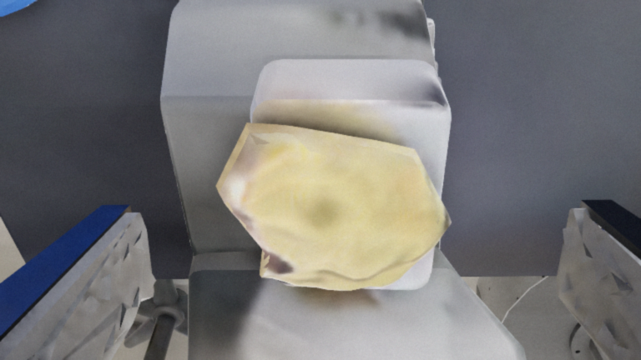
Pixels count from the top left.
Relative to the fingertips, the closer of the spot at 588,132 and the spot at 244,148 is the spot at 244,148.
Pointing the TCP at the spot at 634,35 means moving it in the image up.
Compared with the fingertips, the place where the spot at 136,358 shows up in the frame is lower.
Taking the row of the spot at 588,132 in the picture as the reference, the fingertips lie below it.
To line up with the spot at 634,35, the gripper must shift right.
